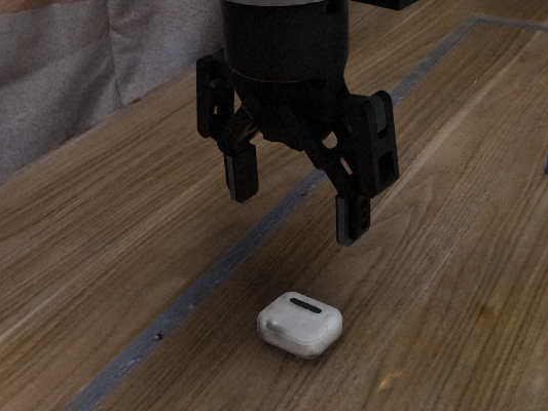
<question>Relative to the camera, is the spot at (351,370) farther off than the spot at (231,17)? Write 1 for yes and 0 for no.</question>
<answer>1</answer>
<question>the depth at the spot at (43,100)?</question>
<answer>about 0.943m</answer>
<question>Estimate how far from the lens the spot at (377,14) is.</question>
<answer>about 1.243m</answer>
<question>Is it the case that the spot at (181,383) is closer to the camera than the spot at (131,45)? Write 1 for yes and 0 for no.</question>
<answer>1</answer>
